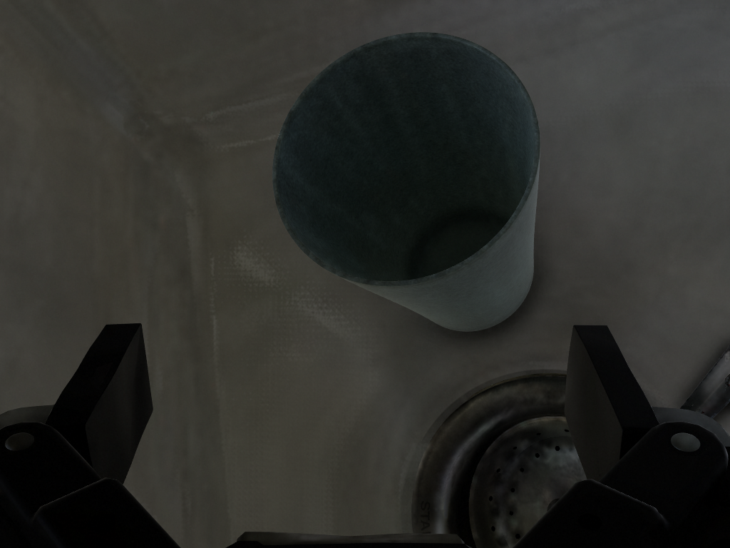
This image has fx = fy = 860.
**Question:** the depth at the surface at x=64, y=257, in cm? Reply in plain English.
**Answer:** About 39.0 cm.

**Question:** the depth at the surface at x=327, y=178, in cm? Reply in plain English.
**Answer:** About 32.1 cm.

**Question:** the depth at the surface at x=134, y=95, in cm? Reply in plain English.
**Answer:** About 45.4 cm.

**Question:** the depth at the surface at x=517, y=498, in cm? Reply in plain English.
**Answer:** About 39.1 cm.

